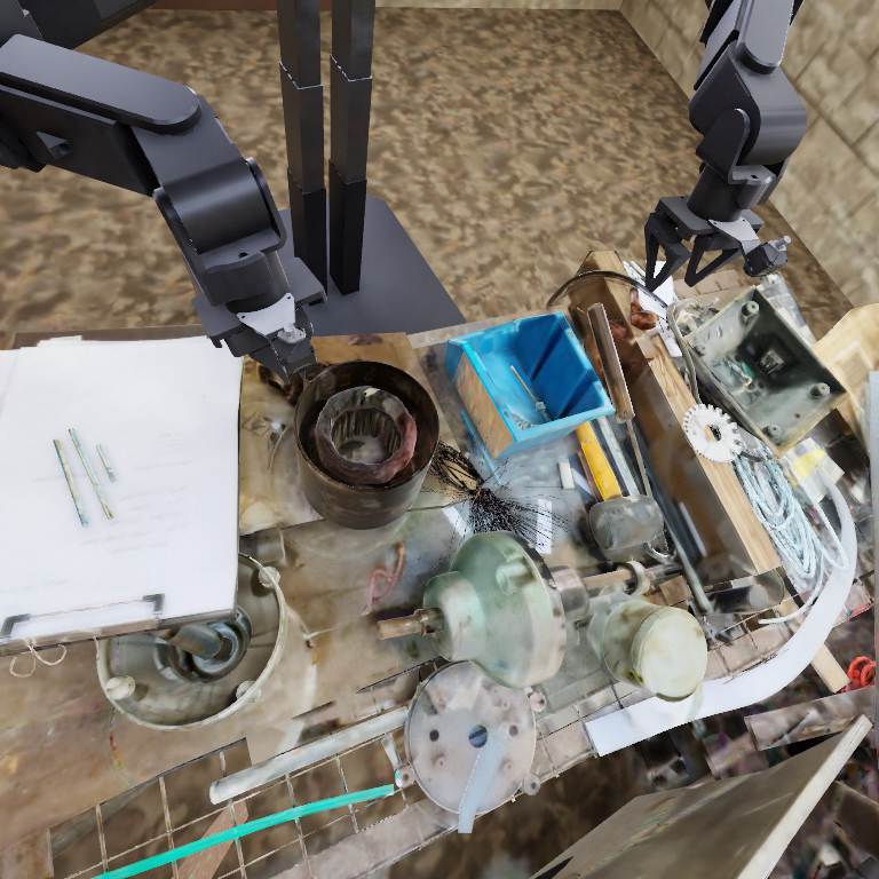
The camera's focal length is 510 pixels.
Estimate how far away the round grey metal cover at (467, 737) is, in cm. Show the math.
Physical size ≈ 14.5 cm
Edges: (405, 724), (534, 751)
Size in pixels = √((534 - 405)² + (751 - 724)²) = 132 px
Depth = focal length · physical size / size in pixels = 510 · 14.5 / 132 = 56.0 cm
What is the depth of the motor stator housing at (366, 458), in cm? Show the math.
Physical size ≈ 19.3 cm
Edges: (366, 360), (366, 529)
Size in pixels = 529 - 360 = 169 px
Depth = focal length · physical size / size in pixels = 510 · 19.3 / 169 = 58.2 cm
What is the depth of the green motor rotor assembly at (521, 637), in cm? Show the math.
Physical size ≈ 13.1 cm
Edges: (512, 688), (537, 552)
Size in pixels = √((537 - 512)² + (688 - 552)²) = 138 px
Depth = focal length · physical size / size in pixels = 510 · 13.1 / 138 = 48.4 cm
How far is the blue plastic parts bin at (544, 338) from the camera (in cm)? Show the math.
Physical size ≈ 17.0 cm
Edges: (466, 408), (583, 350)
Size in pixels = √((583 - 466)² + (408 - 350)²) = 131 px
Depth = focal length · physical size / size in pixels = 510 · 17.0 / 131 = 66.2 cm
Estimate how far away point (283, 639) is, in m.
0.470
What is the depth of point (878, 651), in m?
0.777
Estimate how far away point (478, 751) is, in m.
0.548
